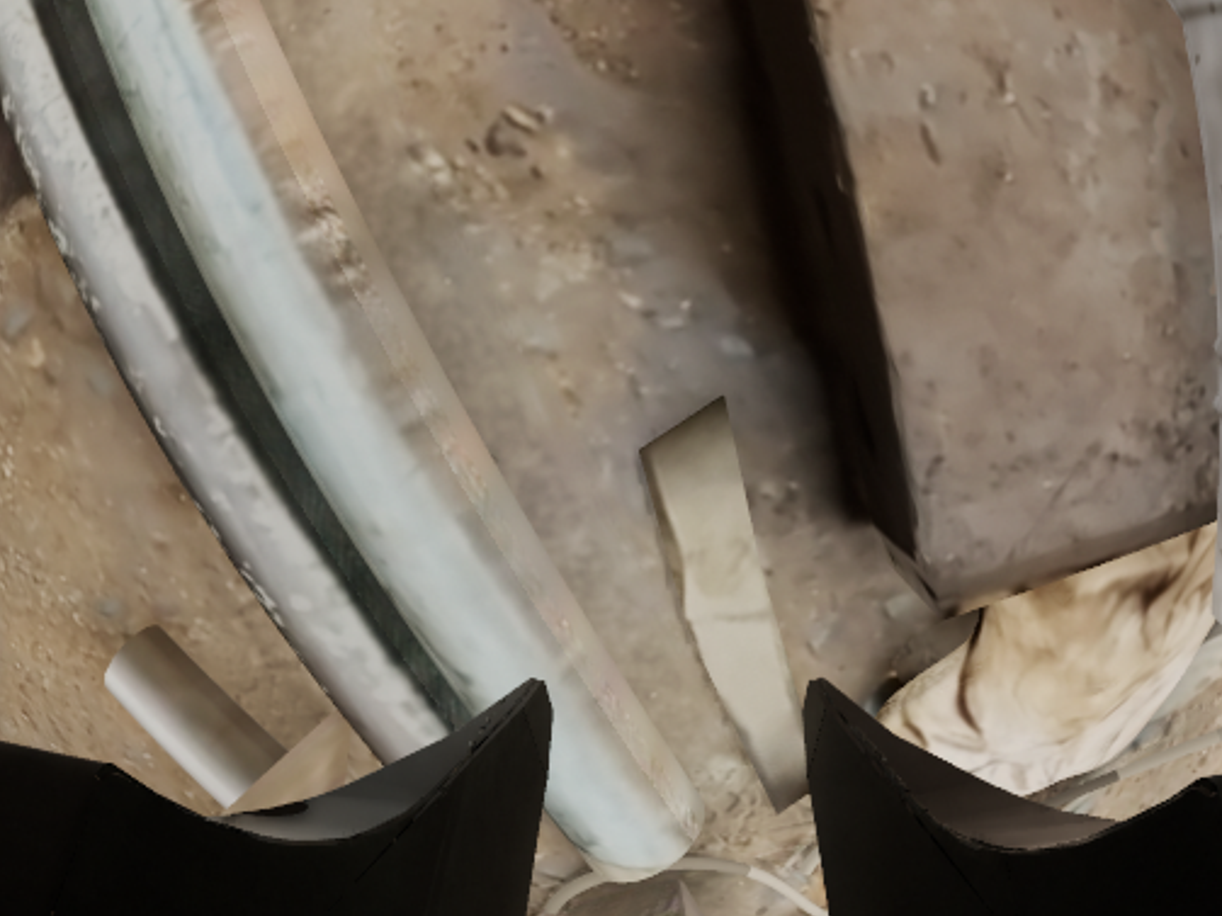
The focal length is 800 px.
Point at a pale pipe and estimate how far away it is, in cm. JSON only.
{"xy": [297, 329], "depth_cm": 17.3}
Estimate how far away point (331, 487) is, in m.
0.192
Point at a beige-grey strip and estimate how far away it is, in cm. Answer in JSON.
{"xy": [693, 453], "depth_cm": 24.7}
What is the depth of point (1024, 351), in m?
0.200
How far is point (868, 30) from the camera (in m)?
0.165
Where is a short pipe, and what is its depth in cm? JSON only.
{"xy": [244, 786], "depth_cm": 21.2}
